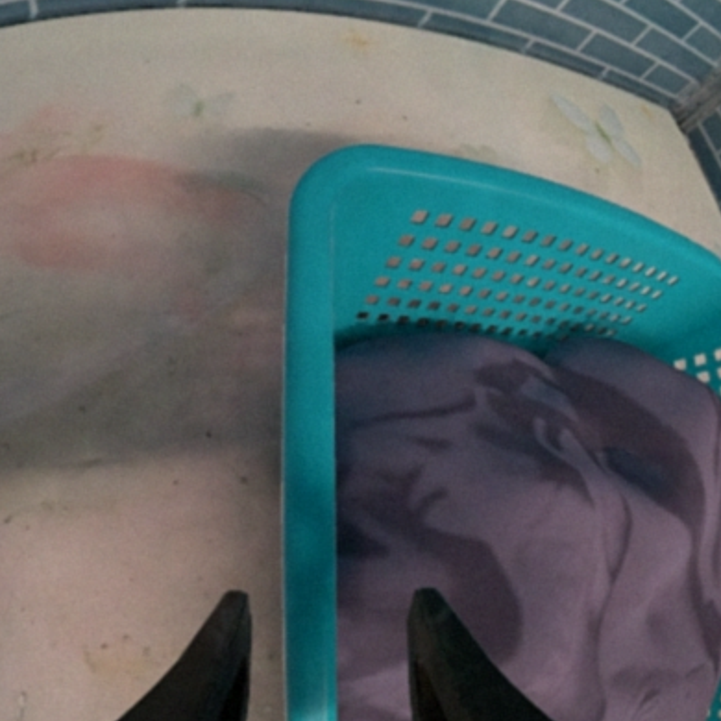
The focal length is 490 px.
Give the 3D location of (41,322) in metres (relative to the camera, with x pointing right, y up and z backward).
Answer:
(-0.152, 0.019, -0.198)

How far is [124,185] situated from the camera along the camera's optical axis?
230 mm

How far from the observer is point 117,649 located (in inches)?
6.73

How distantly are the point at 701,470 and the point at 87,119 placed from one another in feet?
1.190

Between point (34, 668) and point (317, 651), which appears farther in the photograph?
point (34, 668)

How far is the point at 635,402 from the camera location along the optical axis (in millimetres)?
198

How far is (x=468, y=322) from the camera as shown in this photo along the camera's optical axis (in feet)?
0.810

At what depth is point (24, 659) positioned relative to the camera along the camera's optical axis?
153 mm

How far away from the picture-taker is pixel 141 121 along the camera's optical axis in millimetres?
244

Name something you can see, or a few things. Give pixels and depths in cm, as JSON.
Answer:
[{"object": "turquoise plastic basket", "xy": [339, 257], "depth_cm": 18.4}]

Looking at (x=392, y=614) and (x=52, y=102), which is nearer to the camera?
(x=392, y=614)

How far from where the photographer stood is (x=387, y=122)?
303 millimetres

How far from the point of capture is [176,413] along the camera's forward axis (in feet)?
0.690

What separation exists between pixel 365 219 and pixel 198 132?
0.151m

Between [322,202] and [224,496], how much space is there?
0.137m

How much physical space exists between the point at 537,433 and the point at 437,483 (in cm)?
4.2

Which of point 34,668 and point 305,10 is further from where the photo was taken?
point 305,10

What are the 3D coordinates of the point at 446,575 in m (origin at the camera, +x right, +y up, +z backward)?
(0.026, -0.062, -0.131)
